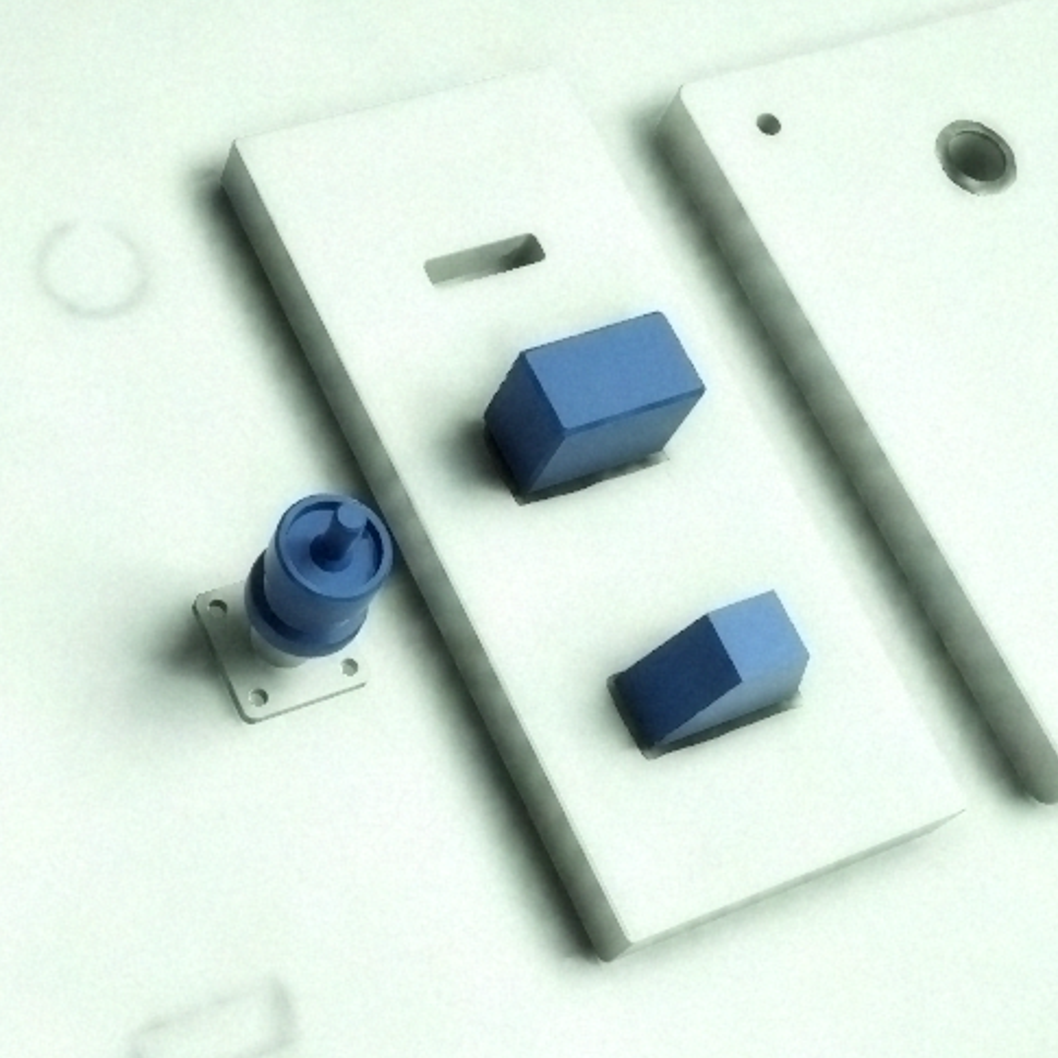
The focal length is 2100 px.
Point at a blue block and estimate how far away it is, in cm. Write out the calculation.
Pixel: (723, 659)
Edge pixels: (623, 701), (800, 635)
Size in the image = √((800 − 623)² + (701 − 635)²) = 189 px
Physical size ≈ 2.2 cm
Depth = focal length × physical size ÷ size in the image = 2100 × 2.2 ÷ 189 = 24.4 cm
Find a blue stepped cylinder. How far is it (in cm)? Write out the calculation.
Pixel: (315, 542)
Edge pixels: (266, 549), (371, 601)
Size in the image = √((371 − 266)² + (601 − 549)²) = 117 px
Physical size ≈ 1.3 cm
Depth = focal length × physical size ÷ size in the image = 2100 × 1.3 ÷ 117 = 23.3 cm
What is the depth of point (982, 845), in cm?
26.7
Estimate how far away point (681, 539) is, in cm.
26.6
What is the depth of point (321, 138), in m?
0.279
